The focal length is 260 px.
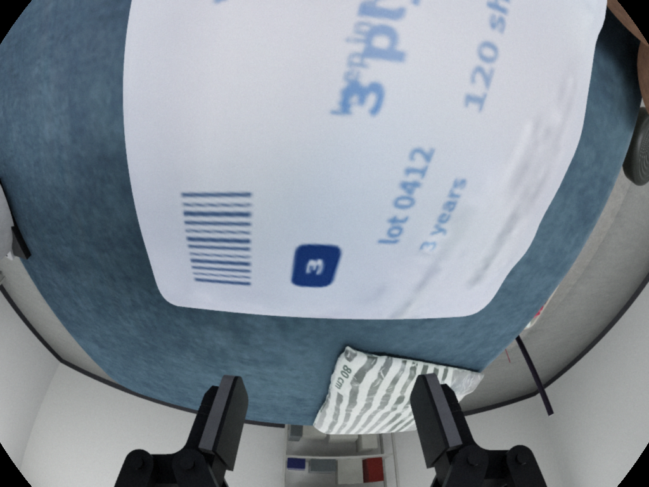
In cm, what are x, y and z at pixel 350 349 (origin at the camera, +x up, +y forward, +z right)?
(-10.4, 24.1, 2.5)

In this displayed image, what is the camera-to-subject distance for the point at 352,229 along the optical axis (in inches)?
2.48

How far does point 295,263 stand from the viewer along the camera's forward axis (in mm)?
70

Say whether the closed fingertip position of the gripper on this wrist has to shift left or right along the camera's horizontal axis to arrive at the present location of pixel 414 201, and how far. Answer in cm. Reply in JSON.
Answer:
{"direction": "right", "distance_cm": 1.8}

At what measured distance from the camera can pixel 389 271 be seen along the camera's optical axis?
7.1cm

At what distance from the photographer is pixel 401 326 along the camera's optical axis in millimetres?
233

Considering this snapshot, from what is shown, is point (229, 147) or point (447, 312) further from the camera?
point (447, 312)

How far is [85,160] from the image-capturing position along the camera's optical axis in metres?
0.129

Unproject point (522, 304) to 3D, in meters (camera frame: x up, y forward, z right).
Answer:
(-0.067, 0.225, 0.217)

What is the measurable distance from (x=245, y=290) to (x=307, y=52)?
0.216 ft

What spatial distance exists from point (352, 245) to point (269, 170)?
0.091 feet

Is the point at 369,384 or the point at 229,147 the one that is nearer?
the point at 229,147

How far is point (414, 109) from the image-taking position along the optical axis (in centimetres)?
4.5

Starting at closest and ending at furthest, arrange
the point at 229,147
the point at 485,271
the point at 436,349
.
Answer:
the point at 229,147 < the point at 485,271 < the point at 436,349

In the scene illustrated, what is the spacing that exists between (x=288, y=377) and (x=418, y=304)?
0.904ft

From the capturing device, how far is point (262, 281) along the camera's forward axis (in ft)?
0.245

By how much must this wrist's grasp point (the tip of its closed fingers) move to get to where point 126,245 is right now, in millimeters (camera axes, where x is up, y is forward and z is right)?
(61, 73, -167)

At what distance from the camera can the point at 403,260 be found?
69mm

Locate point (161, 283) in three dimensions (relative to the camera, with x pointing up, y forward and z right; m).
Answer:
(-0.014, 0.078, -0.057)

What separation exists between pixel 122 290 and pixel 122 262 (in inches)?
1.75

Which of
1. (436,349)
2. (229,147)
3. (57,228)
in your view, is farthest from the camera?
(436,349)

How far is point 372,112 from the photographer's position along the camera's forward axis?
4.6 cm

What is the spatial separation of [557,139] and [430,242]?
0.046 m

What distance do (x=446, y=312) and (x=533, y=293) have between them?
8.82 inches

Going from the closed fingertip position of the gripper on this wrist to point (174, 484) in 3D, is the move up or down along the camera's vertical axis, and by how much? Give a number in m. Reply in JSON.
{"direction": "down", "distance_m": 0.016}

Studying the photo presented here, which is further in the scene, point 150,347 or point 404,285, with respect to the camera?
point 150,347

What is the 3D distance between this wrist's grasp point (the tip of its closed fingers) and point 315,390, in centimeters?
26.4
